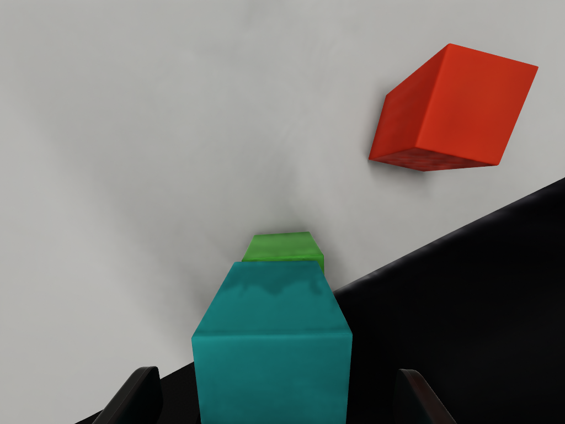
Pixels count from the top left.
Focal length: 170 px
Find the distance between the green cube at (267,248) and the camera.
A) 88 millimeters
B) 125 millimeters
B
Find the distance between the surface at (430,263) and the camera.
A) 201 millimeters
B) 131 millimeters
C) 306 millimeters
A
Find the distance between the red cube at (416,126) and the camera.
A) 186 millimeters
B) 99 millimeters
B
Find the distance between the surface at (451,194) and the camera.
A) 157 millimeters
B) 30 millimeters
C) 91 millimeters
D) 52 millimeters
A
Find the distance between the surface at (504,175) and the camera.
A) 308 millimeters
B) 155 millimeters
B
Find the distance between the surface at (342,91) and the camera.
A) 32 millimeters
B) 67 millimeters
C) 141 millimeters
C
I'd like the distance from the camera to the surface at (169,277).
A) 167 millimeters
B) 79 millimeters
A
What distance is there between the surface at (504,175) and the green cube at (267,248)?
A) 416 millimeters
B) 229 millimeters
B
